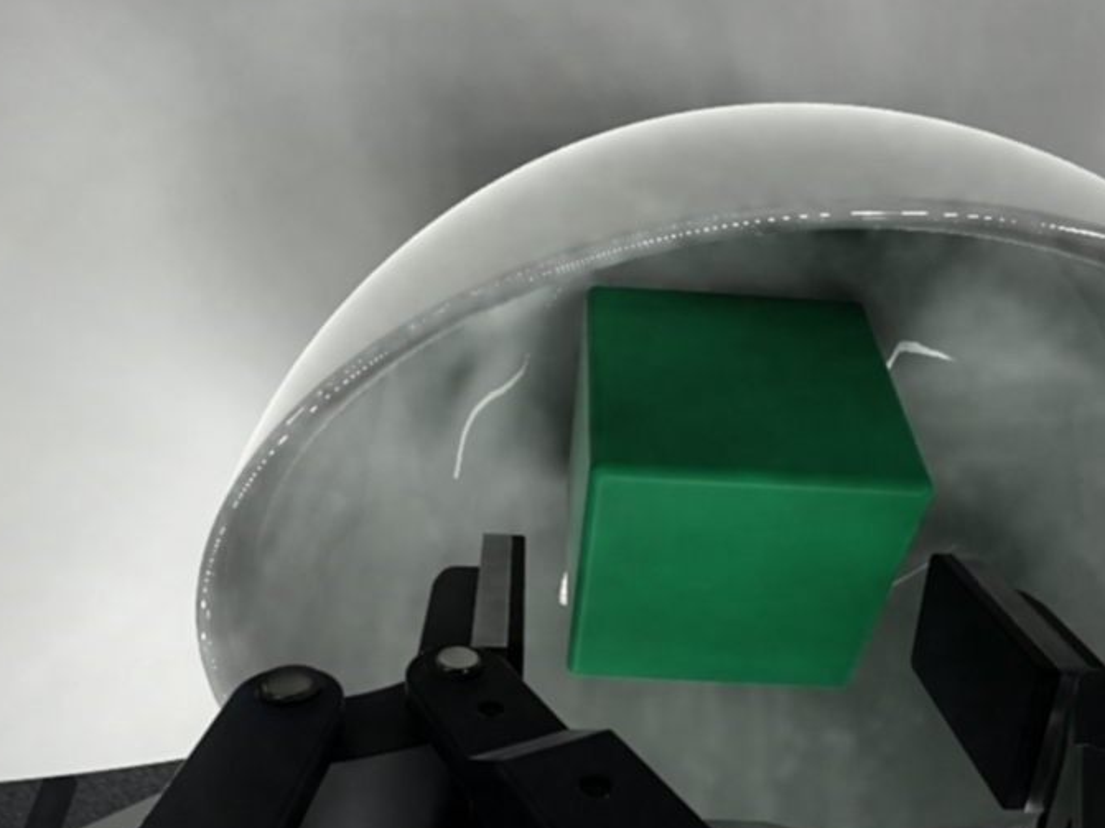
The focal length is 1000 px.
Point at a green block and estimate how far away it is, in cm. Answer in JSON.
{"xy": [704, 435], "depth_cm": 14.7}
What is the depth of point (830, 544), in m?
0.15
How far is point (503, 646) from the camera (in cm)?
12.3
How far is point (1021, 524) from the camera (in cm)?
18.6
